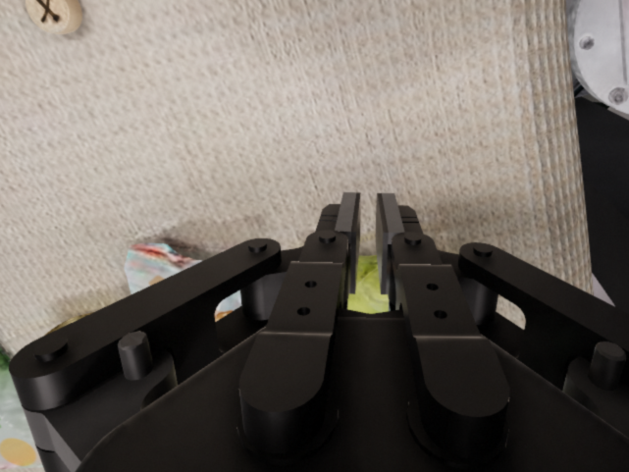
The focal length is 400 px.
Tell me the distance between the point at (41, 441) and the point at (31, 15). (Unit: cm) 23.4 cm
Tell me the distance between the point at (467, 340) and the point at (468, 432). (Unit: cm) 1.5 cm
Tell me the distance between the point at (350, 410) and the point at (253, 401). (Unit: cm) 1.7 cm
